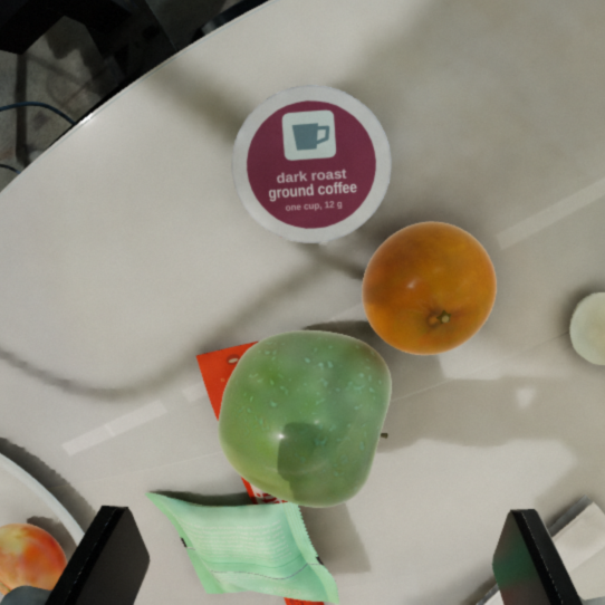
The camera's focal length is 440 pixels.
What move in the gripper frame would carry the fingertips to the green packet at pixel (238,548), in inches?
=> Left by 1.9 inches; down by 4.3 inches; forward by 2.9 inches
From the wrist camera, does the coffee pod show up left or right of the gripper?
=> Left
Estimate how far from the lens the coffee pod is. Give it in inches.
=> Approximately 5.3 inches
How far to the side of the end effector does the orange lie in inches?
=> Right by 1.5 inches
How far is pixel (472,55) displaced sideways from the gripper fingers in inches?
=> Right by 2.4 inches
